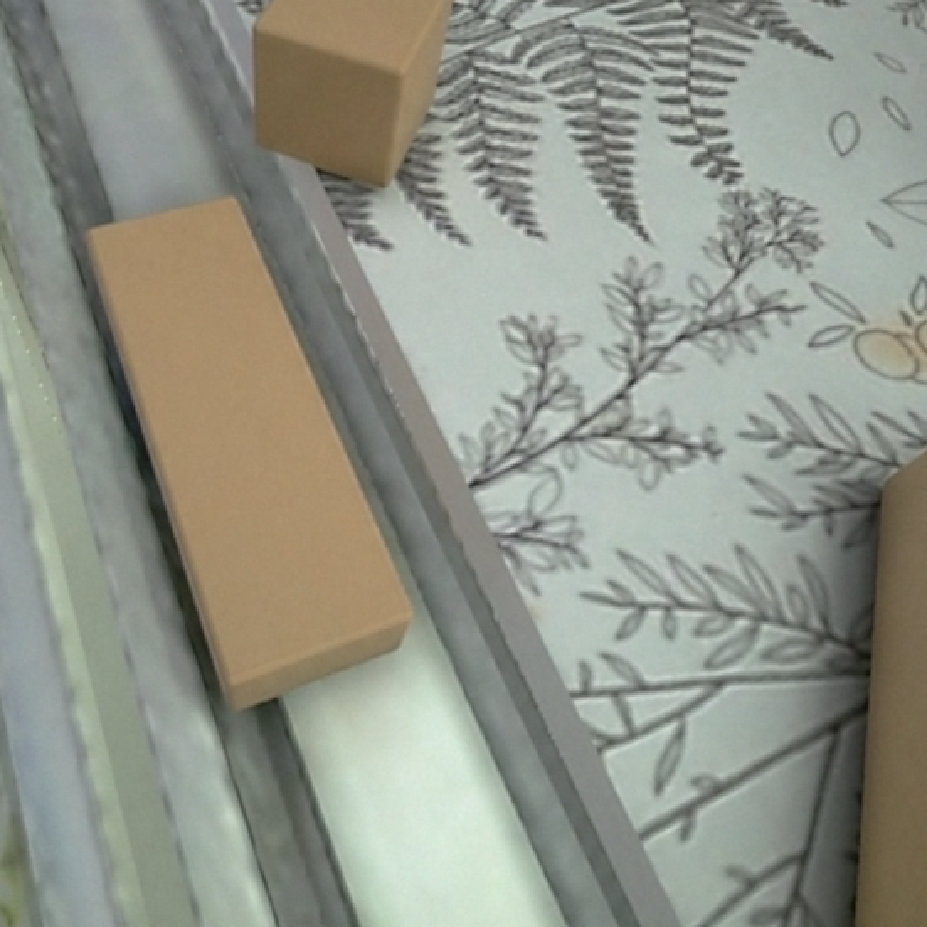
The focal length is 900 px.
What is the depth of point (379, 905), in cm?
10.6
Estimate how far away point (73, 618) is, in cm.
18.1
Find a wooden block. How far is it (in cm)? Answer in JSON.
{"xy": [275, 594], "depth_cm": 10.9}
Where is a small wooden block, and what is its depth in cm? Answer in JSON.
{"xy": [379, 39], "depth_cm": 13.1}
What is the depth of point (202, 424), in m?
0.121
